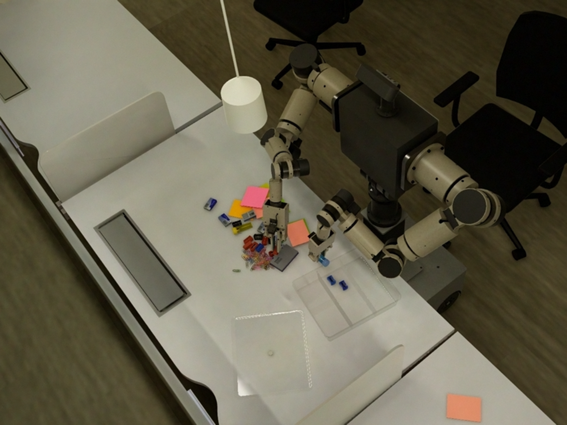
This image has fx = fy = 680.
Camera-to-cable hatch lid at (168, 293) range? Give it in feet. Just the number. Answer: 8.1
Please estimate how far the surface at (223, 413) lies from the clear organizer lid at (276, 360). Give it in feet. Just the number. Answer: 0.8
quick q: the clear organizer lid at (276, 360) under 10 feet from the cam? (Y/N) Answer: Y
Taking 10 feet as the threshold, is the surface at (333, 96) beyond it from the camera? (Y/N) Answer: N
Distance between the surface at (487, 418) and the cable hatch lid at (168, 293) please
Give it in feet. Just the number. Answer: 3.8
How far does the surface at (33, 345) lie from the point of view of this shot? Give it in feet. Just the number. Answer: 10.8
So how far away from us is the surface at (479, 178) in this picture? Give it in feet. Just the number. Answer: 9.9
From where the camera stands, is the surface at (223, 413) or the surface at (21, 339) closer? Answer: surface at (223, 413)
